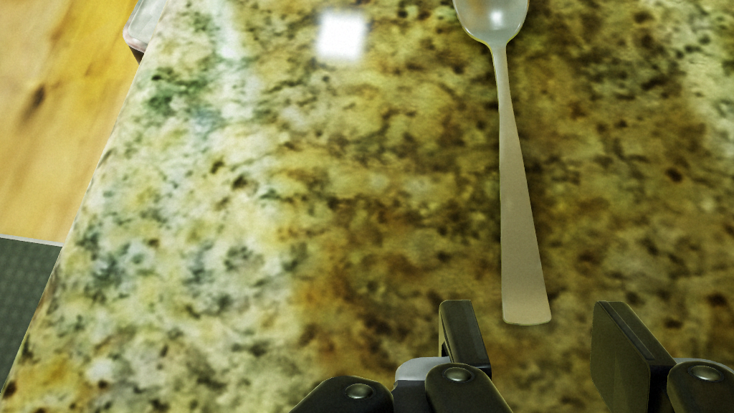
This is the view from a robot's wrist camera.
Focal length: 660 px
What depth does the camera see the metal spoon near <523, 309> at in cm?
22.3 centimetres.
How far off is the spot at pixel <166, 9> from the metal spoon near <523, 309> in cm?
21.0 centimetres.
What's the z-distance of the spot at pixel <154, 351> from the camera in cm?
22.6 centimetres.
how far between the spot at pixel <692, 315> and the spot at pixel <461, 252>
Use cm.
7.9 centimetres.
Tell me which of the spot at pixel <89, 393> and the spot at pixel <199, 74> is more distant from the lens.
The spot at pixel <199, 74>.
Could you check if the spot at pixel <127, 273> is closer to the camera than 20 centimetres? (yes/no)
No.
